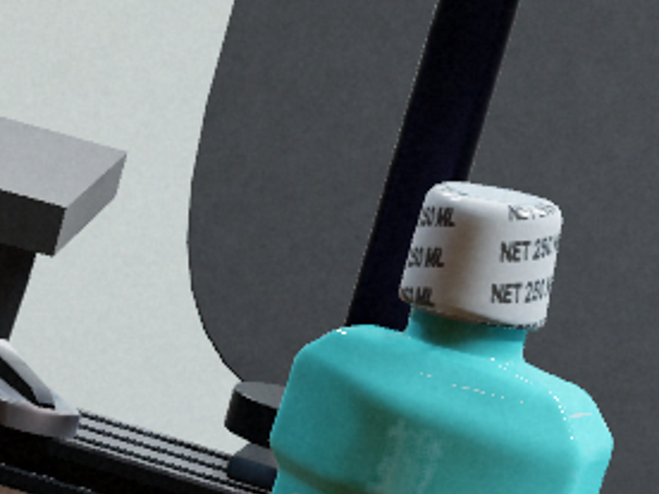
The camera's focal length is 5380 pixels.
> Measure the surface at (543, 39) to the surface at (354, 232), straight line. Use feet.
approx. 0.5 ft
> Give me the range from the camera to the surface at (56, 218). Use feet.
approx. 8.4 ft
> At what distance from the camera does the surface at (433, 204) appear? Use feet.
approx. 4.0 ft
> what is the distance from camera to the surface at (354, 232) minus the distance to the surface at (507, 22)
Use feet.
approx. 4.2 ft
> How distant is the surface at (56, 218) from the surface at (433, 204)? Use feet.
approx. 4.5 ft
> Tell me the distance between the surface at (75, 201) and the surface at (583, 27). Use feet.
approx. 1.3 ft
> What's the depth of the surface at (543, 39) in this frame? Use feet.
approx. 9.6 ft
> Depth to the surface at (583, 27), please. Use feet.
approx. 9.6 ft
